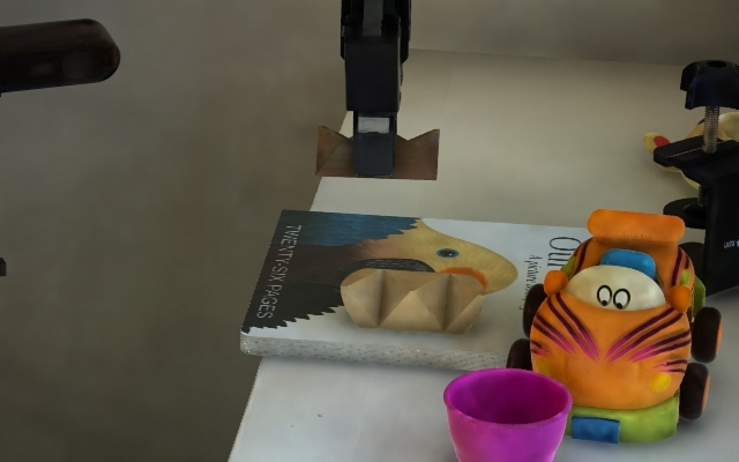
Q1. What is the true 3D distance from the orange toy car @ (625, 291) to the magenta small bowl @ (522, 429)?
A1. 0.10 m

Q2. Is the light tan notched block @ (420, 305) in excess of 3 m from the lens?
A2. nope

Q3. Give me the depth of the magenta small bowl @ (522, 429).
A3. 1.14 m

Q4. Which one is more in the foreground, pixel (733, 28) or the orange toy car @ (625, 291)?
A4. the orange toy car @ (625, 291)

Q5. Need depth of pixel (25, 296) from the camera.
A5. 1.84 m

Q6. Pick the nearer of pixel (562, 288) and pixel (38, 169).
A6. pixel (562, 288)

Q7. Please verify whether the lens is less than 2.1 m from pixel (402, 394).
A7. yep

